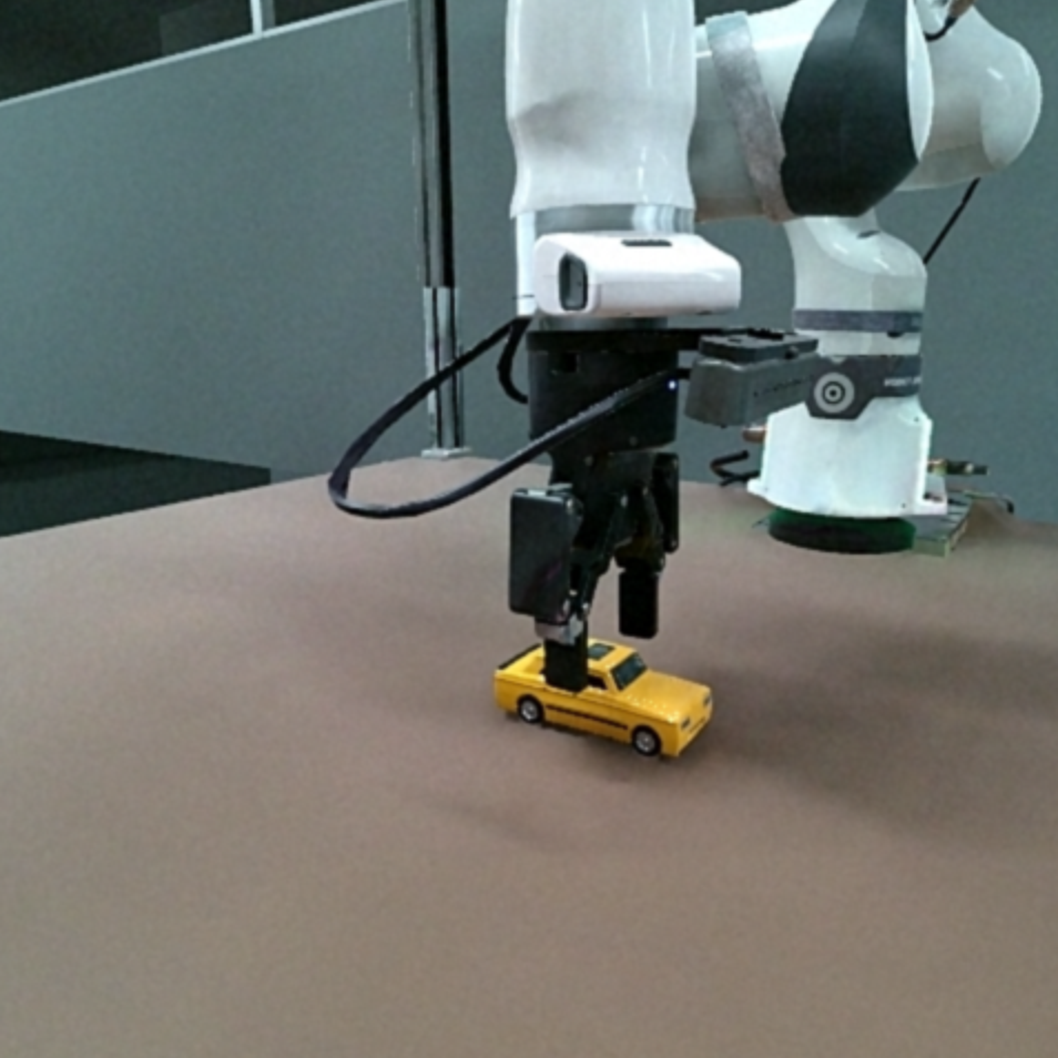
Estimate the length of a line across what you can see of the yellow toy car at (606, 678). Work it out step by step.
True span ~ 4.8 cm
Edge pixels: (592, 731), (616, 645)
Apparent span = sqrt((616 - 592)**2 + (731 - 645)**2) = 89 px
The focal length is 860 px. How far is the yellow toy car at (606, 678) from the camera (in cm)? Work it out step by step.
Distance from the camera = focal length * true span / apparent span = 860 * 4.8 / 89 = 46.4 cm
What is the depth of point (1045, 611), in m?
0.634
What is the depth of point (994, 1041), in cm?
26.1
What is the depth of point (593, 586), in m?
0.414
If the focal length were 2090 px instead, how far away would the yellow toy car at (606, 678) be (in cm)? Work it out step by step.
Distance from the camera = focal length * true span / apparent span = 2090 * 4.8 / 89 = 112.7 cm
